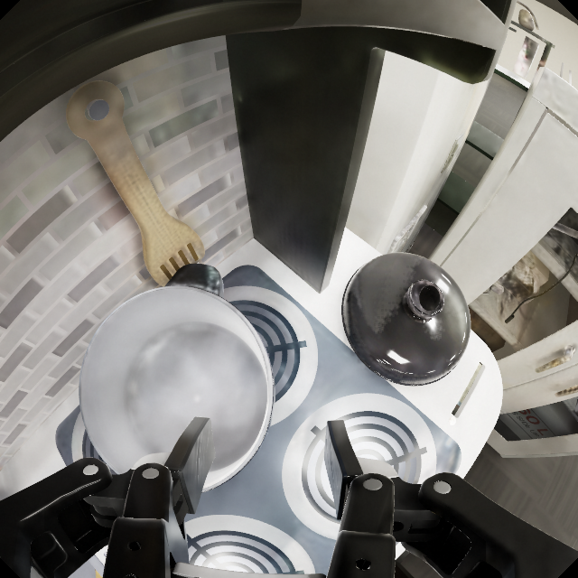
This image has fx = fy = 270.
* **the wooden spatula @ (118, 156) z-depth:** 4 inches.
* **estimated depth of pixel (346, 299):** 8 inches.
* **the black cookware @ (429, 336) observed depth:** 7 inches.
* **relative depth pixel (130, 327) wrt pixel (88, 121):** 4 inches.
* **pixel (446, 336) camera range:** 7 inches.
* **line length the wooden spatula @ (118, 156) to pixel (346, 299):** 7 inches.
* **pixel (498, 435) z-depth:** 29 inches.
* **farther target (pixel (377, 301), pixel (549, 377)):** Pixel (549, 377).
